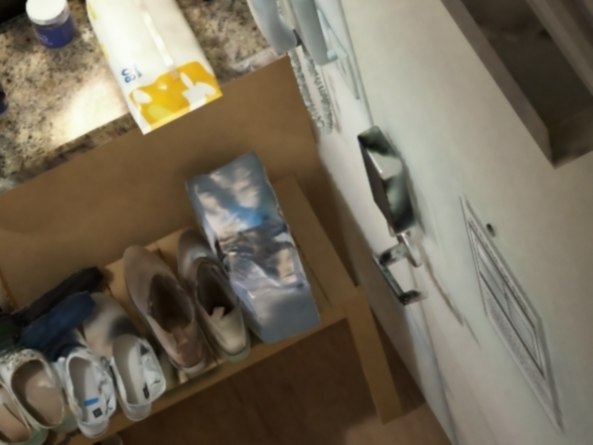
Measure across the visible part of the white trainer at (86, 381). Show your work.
True size ≈ 7.5 cm
Endpoints: (66, 391), (108, 372)
Apparent size = √((108 - 66)² + (391 - 372)²) = 46 px
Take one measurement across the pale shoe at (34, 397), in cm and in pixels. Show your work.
True size ≈ 7.8 cm
Endpoints: (21, 407), (60, 380)
Apparent size = √((60 - 21)² + (407 - 380)²) = 47 px
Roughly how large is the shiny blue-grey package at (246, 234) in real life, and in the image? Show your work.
True size ≈ 29.9 cm
Endpoints: (219, 168), (288, 337)
Apparent size = √((288 - 219)² + (337 - 168)²) = 183 px
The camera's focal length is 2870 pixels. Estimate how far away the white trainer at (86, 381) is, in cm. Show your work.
Distance = focal length · true size / apparent size = 2870 · 7.5 / 46 = 467.9 cm
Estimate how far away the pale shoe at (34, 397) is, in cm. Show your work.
Distance = focal length · true size / apparent size = 2870 · 7.8 / 47 = 476.3 cm
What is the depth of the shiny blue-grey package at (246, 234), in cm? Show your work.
Distance = focal length · true size / apparent size = 2870 · 29.9 / 183 = 468.9 cm
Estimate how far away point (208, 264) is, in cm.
464.1
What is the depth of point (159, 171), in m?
4.74
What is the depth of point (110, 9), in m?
4.56
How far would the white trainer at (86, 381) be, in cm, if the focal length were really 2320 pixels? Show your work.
Distance = focal length · true size / apparent size = 2320 · 7.5 / 46 = 378.3 cm
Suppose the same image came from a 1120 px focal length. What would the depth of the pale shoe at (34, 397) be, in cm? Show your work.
Distance = focal length · true size / apparent size = 1120 · 7.8 / 47 = 185.9 cm
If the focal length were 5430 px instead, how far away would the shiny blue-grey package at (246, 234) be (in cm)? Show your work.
Distance = focal length · true size / apparent size = 5430 · 29.9 / 183 = 887.2 cm
